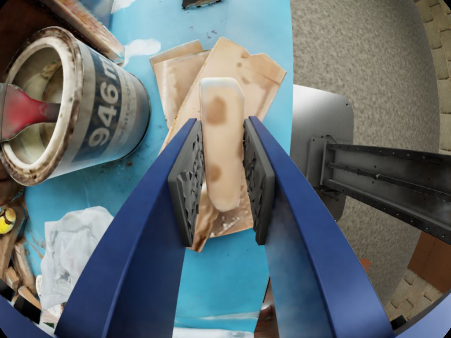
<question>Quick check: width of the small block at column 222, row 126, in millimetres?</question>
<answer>18 millimetres</answer>
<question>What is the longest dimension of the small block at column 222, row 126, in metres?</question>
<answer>0.063 metres</answer>
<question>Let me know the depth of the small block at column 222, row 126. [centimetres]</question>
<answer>8.3 centimetres</answer>
